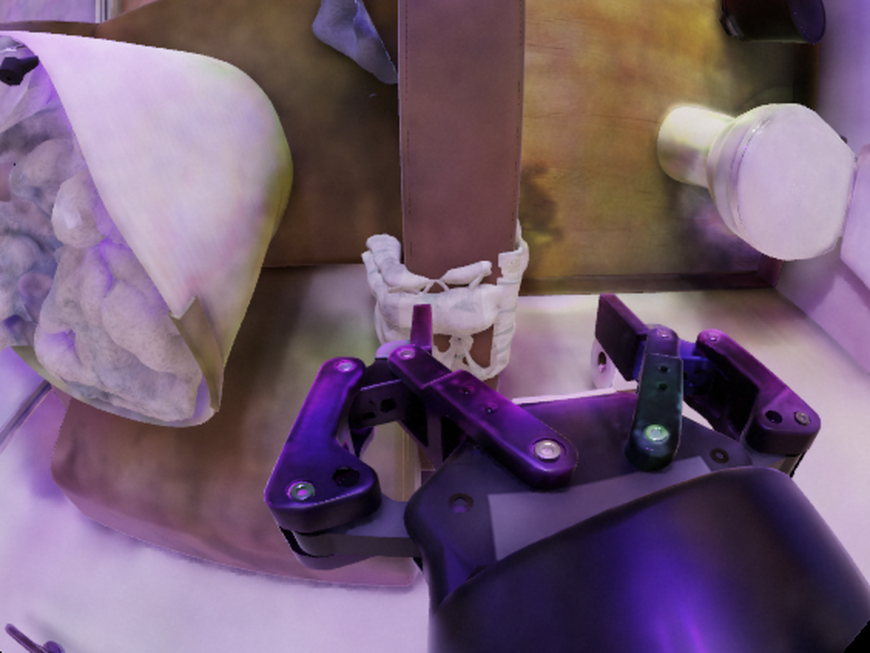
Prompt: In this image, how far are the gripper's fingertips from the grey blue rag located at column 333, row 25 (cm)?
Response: 44.9

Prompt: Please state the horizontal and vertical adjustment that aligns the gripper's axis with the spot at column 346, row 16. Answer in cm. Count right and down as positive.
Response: (-14.4, -24.3)

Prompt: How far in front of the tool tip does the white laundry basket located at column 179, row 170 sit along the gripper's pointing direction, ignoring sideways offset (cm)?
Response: 13.4

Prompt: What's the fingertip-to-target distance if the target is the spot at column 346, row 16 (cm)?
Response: 44.8

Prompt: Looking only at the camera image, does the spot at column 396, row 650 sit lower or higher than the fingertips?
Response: lower

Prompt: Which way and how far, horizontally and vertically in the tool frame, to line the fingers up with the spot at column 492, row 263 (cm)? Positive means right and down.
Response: (2.0, 3.6)

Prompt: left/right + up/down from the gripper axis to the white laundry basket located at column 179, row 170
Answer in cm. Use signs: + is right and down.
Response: (-25.0, -6.2)

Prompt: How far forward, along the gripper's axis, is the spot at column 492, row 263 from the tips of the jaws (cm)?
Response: 17.4

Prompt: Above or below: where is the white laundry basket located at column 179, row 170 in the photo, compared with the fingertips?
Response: above

